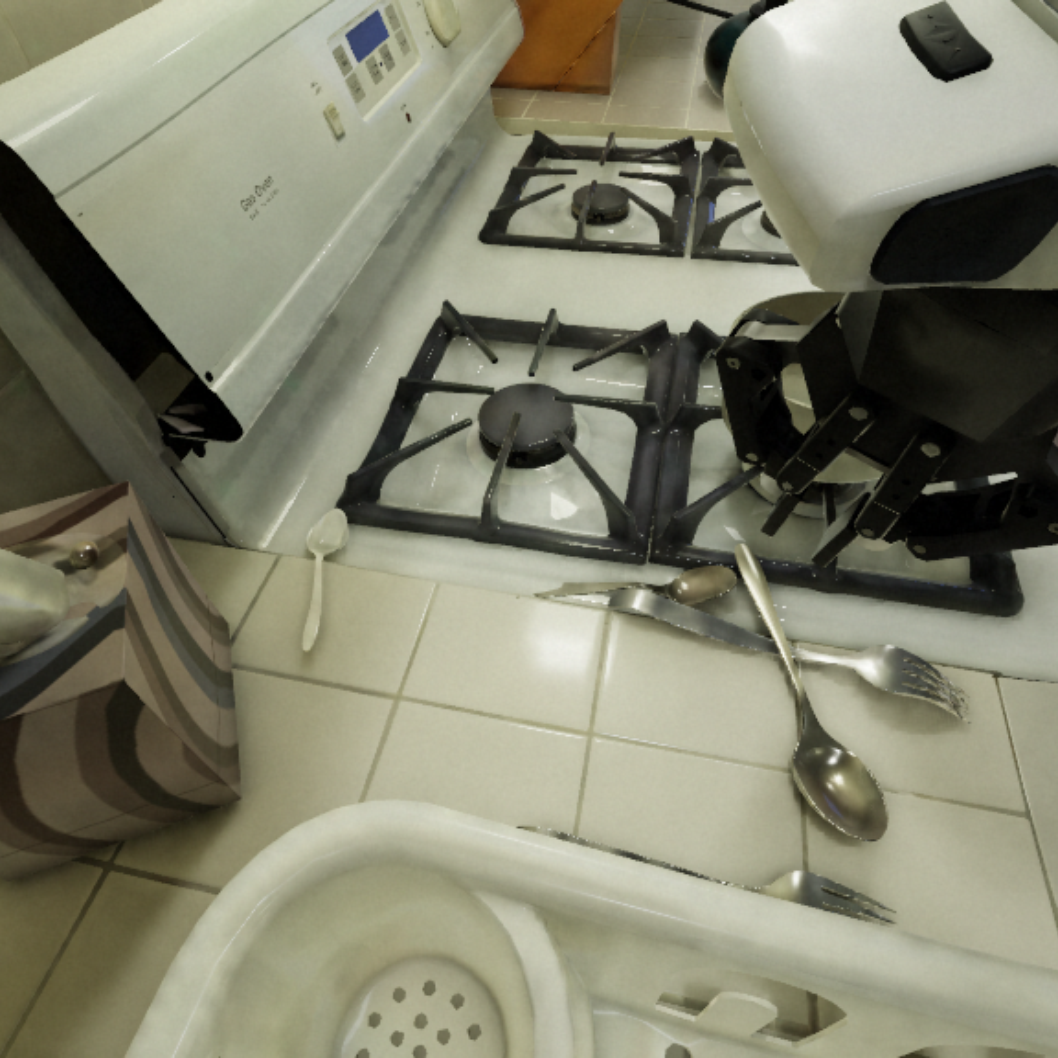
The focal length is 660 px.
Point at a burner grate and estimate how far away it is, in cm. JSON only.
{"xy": [403, 406], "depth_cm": 55.0}
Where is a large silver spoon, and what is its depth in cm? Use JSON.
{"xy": [829, 765], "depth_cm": 34.7}
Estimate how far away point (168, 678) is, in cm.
28.6
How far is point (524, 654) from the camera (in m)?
0.392
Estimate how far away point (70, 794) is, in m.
0.281
